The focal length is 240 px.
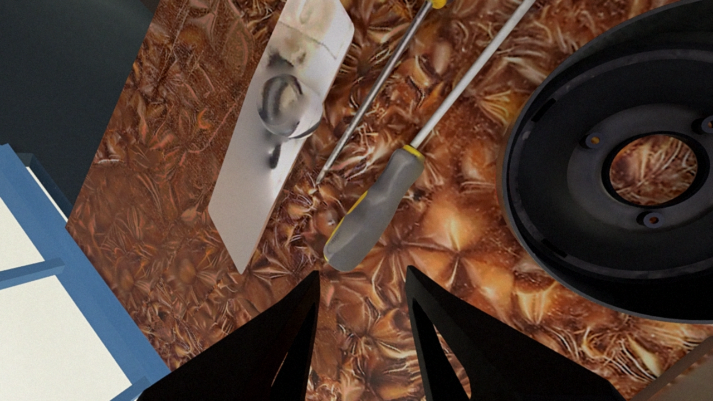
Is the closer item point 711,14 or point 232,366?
point 232,366

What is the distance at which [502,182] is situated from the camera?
0.137m

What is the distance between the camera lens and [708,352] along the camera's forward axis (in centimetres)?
13.6

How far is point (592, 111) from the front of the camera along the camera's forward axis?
5.55 inches

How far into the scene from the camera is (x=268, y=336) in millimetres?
61

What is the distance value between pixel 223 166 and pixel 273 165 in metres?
0.049

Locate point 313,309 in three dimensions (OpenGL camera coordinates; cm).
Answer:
(-1.9, -4.8, -10.5)

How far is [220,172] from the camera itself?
19.9 centimetres

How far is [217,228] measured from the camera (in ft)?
0.681

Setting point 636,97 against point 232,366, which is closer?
point 232,366

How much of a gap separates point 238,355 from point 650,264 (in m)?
0.222

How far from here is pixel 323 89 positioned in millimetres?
163

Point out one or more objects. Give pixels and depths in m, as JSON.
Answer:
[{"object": "white elongated block", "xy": [296, 95], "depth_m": 0.142}, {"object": "screwdriver", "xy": [435, 4], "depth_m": 0.152}]

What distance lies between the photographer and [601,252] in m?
0.149

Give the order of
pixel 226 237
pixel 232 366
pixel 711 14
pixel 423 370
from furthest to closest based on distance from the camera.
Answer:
1. pixel 226 237
2. pixel 711 14
3. pixel 423 370
4. pixel 232 366

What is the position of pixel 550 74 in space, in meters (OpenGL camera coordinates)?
(0.101, 0.066, -0.124)

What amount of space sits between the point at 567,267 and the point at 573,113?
97 millimetres

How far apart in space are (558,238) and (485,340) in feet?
0.470
